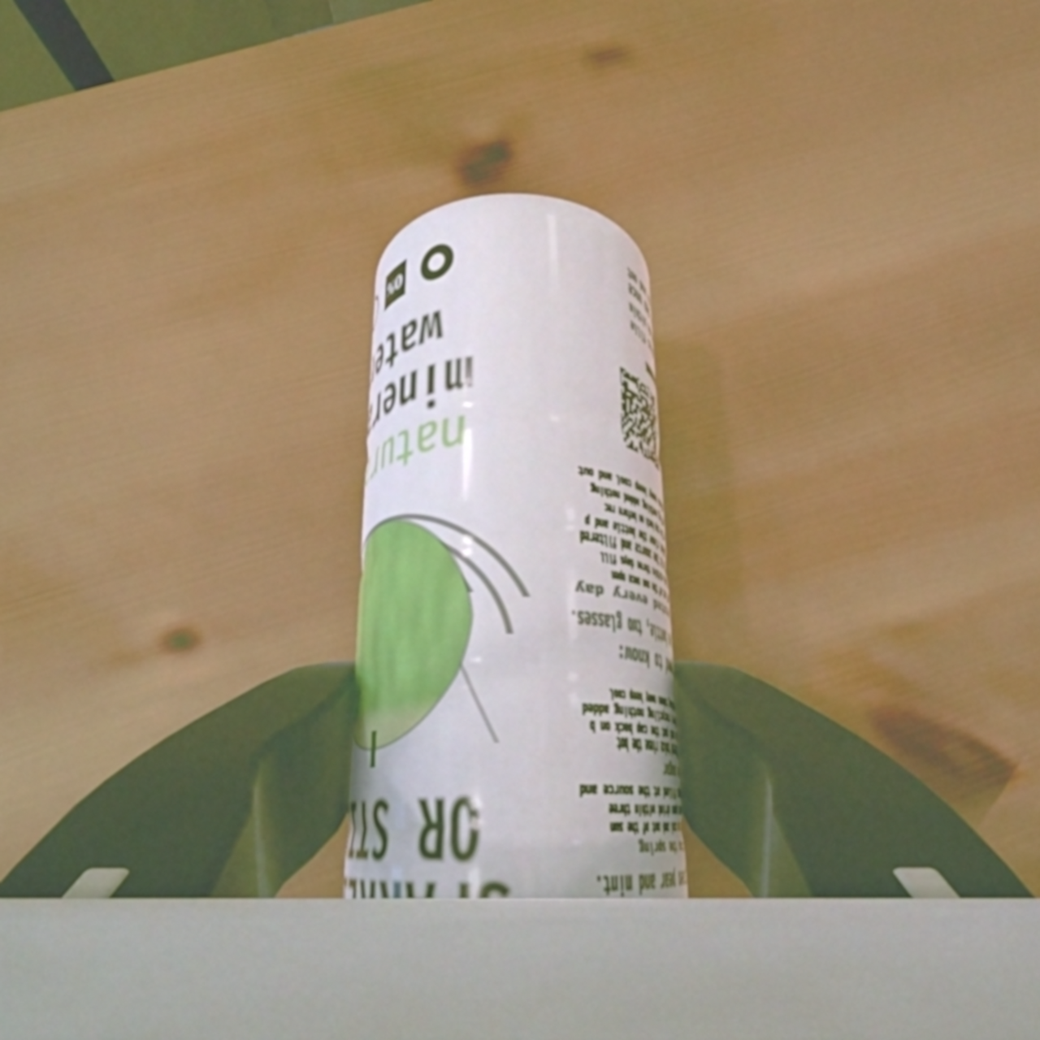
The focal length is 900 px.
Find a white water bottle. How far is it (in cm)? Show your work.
Position in the image: (527, 374)
Edges: (361, 546), (665, 546)
Span in the image = 665 - 361 = 304 px
Physical span ~ 5.7 cm
Distance from the camera = focal length * physical span / span in the image = 900 * 5.7 / 304 = 16.9 cm
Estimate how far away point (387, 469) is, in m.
0.17
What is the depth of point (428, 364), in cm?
16.8
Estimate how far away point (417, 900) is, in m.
0.08
